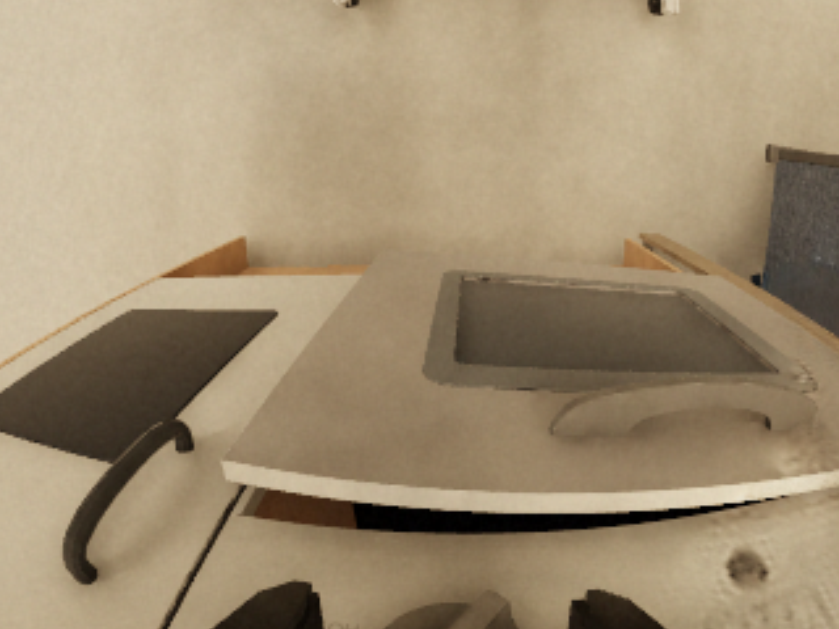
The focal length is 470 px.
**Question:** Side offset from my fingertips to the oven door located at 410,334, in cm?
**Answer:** 2.6 left

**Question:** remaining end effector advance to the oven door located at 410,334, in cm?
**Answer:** 16.4

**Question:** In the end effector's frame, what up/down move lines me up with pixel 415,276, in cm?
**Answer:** 8.1 up

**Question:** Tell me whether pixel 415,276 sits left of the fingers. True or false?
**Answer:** true

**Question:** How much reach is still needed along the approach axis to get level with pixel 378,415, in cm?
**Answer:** 8.8

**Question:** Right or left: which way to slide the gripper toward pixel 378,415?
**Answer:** left

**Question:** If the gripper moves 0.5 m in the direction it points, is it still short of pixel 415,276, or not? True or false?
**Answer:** false

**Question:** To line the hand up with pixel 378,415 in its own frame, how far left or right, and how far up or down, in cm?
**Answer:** 2.9 left; 2.4 up

